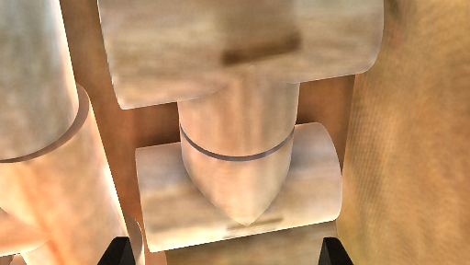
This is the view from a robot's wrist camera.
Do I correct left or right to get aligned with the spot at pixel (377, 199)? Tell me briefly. right
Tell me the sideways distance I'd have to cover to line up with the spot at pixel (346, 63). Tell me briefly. 2.8cm to the right to line up with the spot at pixel (346, 63).
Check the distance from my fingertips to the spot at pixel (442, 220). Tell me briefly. The fingertips are 5.5cm from the spot at pixel (442, 220).
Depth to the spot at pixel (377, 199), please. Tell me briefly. The spot at pixel (377, 199) sits about 17.4cm away.
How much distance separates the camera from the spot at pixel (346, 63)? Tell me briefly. The spot at pixel (346, 63) sits about 12.2cm away.
